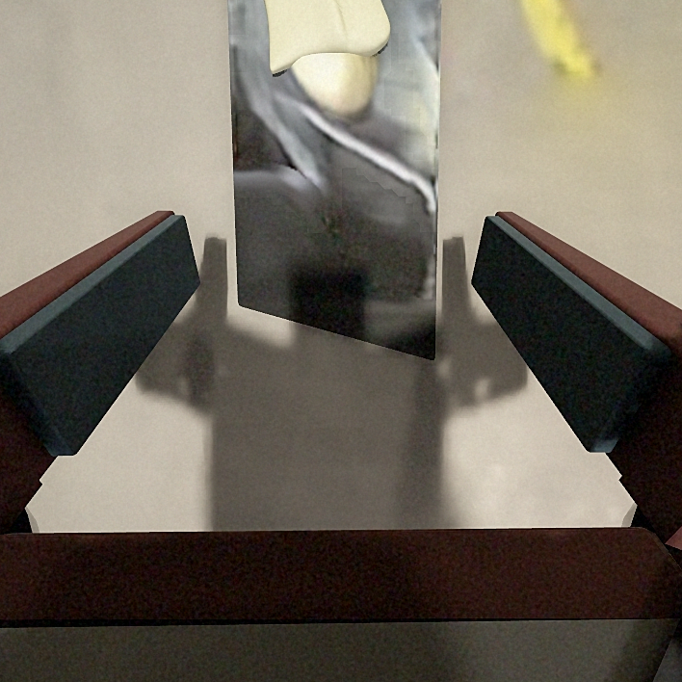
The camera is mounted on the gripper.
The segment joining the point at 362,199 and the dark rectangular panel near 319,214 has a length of 1.6 centimetres.
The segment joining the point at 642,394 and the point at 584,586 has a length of 3.6 centimetres.
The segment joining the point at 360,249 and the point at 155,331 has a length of 7.5 centimetres.
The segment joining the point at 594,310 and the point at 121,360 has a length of 7.8 centimetres.
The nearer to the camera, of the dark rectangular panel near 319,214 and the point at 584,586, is the point at 584,586.
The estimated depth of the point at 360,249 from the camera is 12.8 centimetres.
